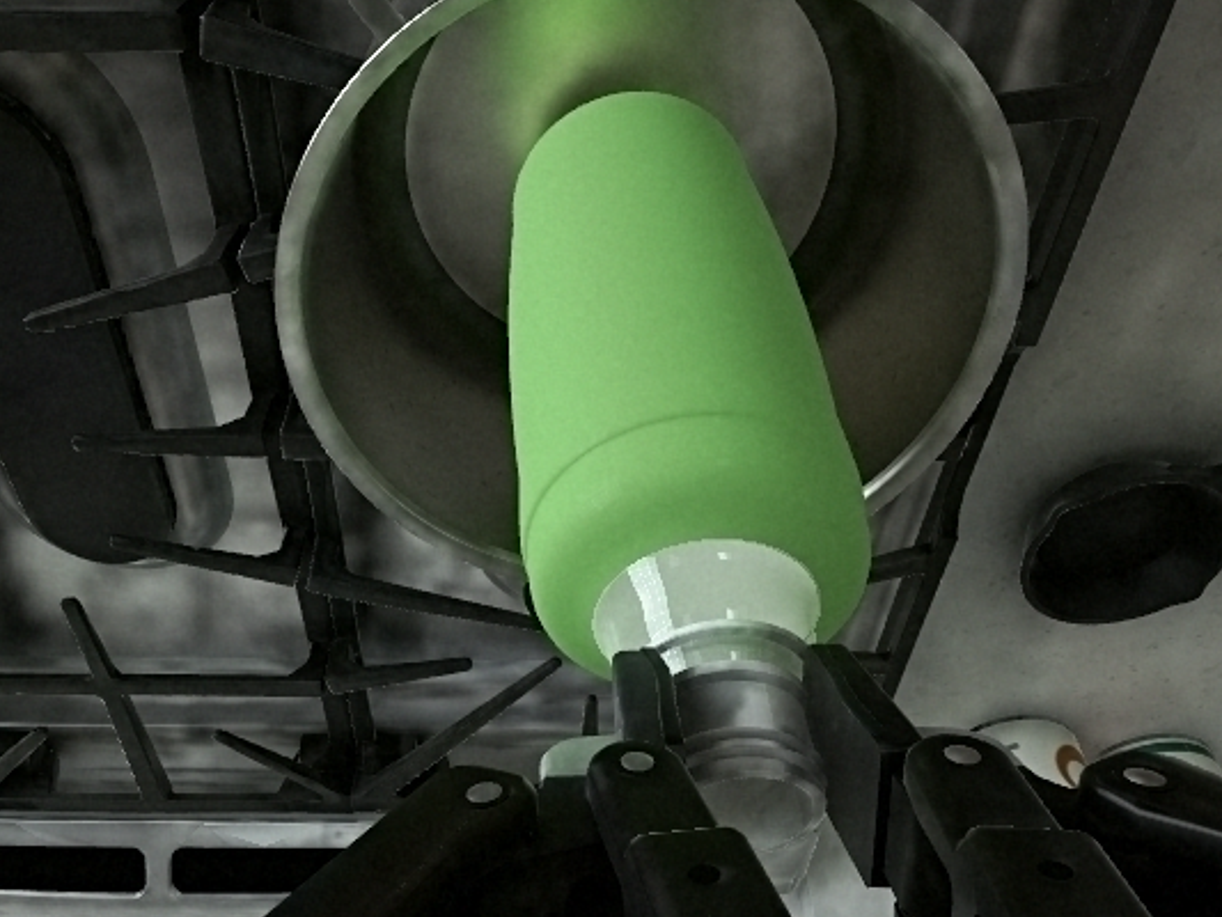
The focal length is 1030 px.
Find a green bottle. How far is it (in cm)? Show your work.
Position in the image: (645, 319)
Endpoints: (520, 484), (854, 462)
Apparent span = √((854 - 520)² + (484 - 462)²) = 335 px
Actual span ≈ 6.1 cm
Depth = focal length · actual span / apparent span = 1030 · 6.1 / 335 = 18.8 cm
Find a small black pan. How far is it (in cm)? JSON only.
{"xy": [1142, 539], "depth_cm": 48.7}
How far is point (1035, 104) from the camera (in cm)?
30.9
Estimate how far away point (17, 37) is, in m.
0.296
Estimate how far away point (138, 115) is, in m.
0.384
